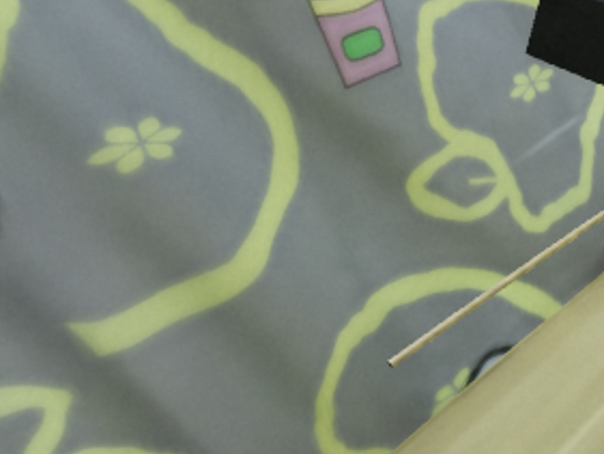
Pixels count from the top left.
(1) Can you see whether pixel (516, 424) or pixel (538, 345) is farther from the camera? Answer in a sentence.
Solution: Pixel (538, 345) is further away.
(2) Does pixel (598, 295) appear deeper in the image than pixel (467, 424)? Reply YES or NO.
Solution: YES.
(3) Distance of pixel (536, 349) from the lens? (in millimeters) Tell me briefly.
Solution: Close to 349 millimetres.
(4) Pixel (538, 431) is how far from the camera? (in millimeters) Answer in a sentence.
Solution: The camera is 281 millimetres from pixel (538, 431).
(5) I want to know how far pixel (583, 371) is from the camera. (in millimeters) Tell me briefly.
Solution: Looks like 306 millimetres.
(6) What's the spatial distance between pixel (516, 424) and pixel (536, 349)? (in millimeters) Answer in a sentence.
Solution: I get 72 millimetres.
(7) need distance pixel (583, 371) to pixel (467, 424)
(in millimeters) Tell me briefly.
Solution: About 76 millimetres, straight-line.
